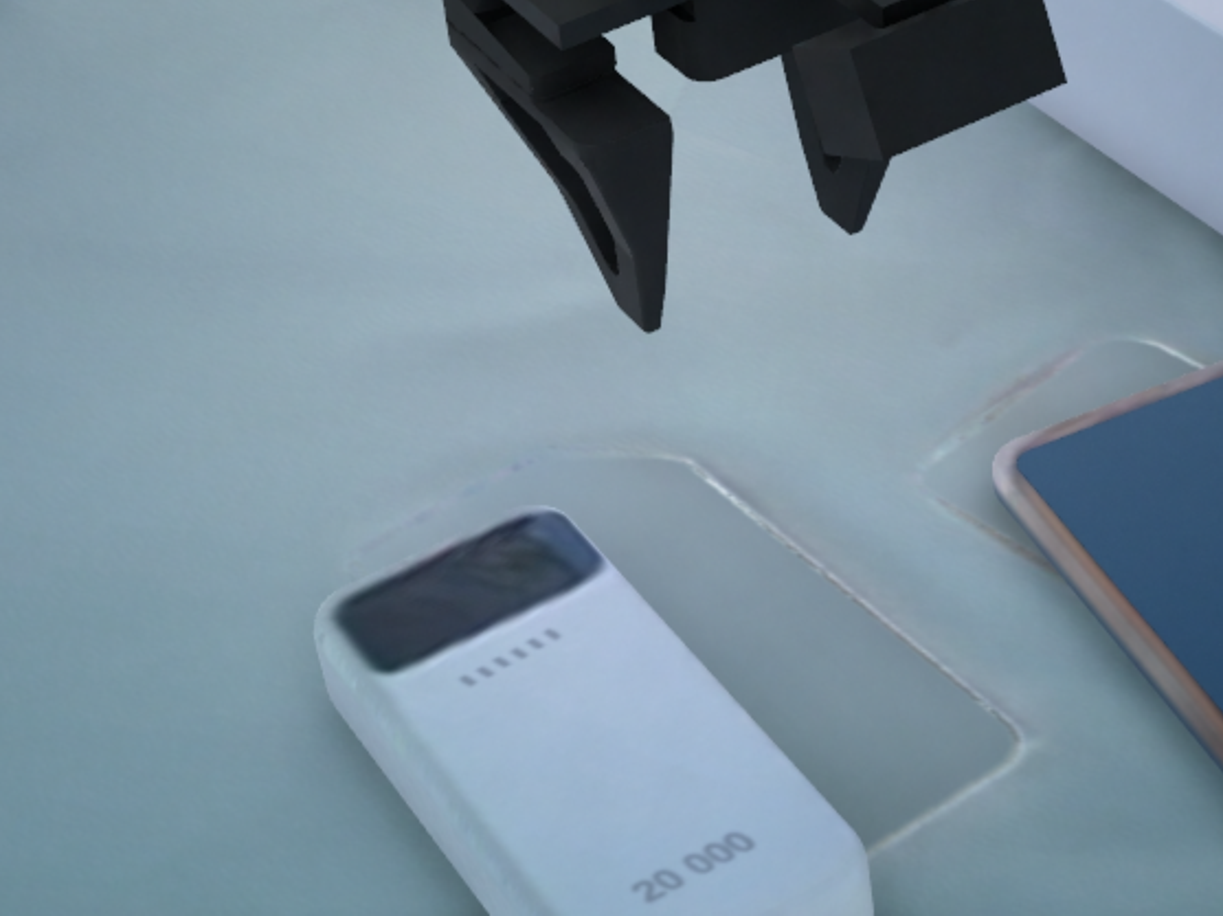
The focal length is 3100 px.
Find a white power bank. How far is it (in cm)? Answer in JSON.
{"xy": [470, 721], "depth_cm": 70.5}
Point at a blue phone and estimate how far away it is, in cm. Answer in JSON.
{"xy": [1195, 581], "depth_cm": 74.1}
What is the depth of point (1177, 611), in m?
0.73
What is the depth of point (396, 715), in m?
0.71
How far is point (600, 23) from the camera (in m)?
0.62
